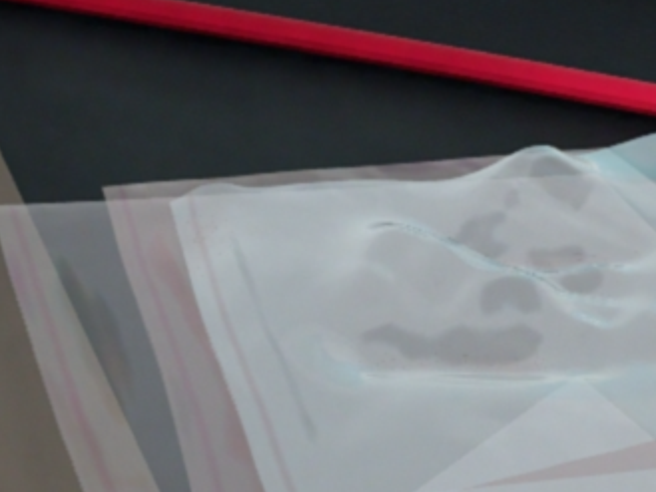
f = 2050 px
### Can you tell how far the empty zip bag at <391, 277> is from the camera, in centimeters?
27.5 cm

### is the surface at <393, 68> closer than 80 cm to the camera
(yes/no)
yes

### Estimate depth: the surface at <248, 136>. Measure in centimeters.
32.0 cm

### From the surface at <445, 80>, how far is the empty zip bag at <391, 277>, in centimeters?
7.0 cm

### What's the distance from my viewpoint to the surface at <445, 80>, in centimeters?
33.7 cm

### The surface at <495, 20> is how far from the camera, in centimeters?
34.6 cm

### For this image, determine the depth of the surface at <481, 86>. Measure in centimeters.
33.6 cm

